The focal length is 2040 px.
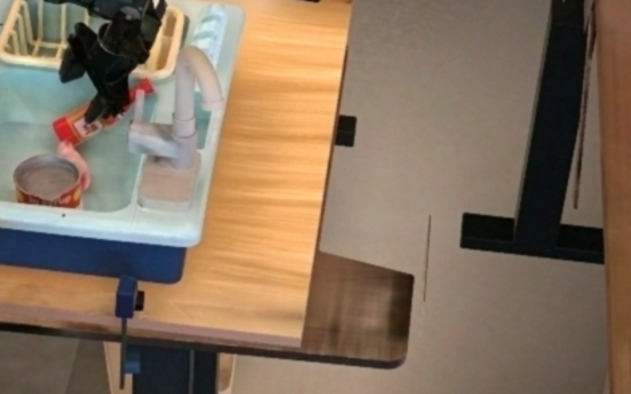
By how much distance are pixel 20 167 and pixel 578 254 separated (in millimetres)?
1320

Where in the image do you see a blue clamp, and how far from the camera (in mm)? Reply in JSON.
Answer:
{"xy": [127, 298], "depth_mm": 1929}

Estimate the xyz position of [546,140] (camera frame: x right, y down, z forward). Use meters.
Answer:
(0.337, -0.082, 2.980)

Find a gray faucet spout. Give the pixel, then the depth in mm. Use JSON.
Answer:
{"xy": [190, 56], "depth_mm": 1888}

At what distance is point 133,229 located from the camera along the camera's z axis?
1.941m

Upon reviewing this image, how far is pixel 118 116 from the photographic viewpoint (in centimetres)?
203.4

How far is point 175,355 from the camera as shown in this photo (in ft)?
6.920

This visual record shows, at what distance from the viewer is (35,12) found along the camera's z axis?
2.232 m

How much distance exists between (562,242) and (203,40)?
1125 mm

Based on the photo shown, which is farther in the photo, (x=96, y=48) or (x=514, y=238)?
(x=514, y=238)

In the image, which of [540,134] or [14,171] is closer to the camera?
[14,171]

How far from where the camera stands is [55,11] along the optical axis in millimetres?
2229

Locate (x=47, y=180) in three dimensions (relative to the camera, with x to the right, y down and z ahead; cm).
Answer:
(-26.2, -1.6, 200.0)

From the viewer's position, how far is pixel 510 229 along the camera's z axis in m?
3.143

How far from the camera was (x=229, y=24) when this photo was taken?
2206mm

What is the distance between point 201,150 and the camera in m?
2.038

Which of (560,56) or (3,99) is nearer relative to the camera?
(3,99)

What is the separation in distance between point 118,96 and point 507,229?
123.7cm

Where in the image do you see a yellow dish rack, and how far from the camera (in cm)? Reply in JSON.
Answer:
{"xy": [8, 59], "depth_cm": 212.2}

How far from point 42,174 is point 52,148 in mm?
107
